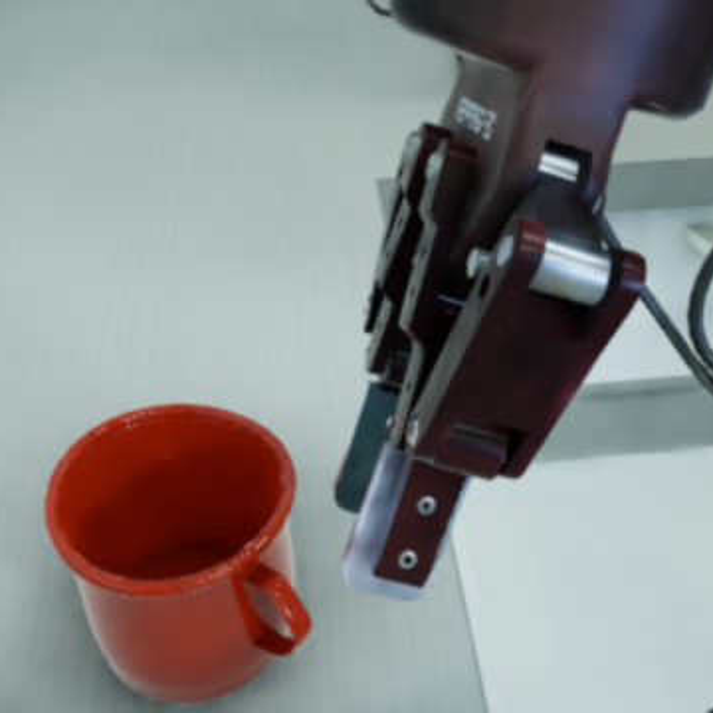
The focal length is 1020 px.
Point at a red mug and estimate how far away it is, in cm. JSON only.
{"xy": [189, 609], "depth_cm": 35.0}
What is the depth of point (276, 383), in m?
0.535
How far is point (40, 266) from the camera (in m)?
0.619
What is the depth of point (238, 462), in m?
0.408
